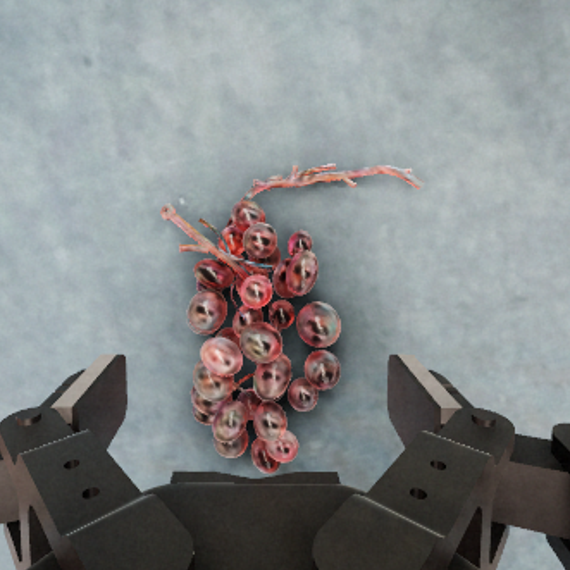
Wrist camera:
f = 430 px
How much up-down offset separates point column 155, row 422 from the TCP's approach line in the tool frame?
0.062 metres down
To center the gripper on point column 155, row 422, go left or right?
left
if the hand moves 0.045 metres straight ahead, does it still fall short of point column 155, row 422
yes
